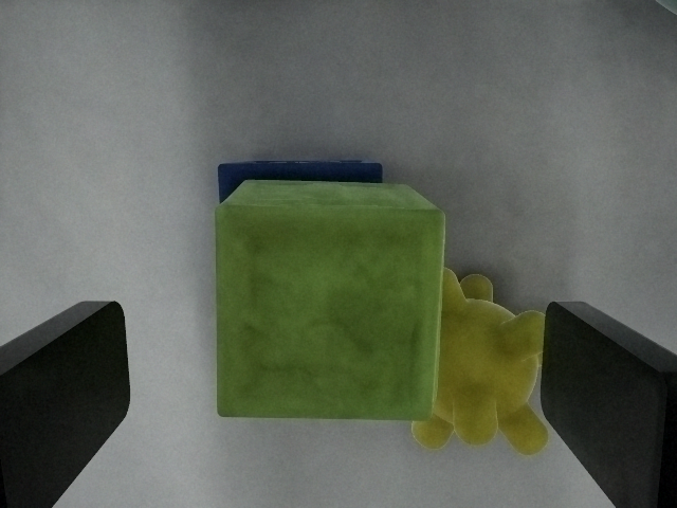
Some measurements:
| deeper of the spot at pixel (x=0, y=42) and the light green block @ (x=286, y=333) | The spot at pixel (x=0, y=42). |
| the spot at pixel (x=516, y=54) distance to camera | 225 millimetres. |
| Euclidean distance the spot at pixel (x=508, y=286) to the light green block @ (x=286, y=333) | 141 millimetres. |
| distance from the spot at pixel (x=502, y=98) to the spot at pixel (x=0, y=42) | 205 millimetres. |
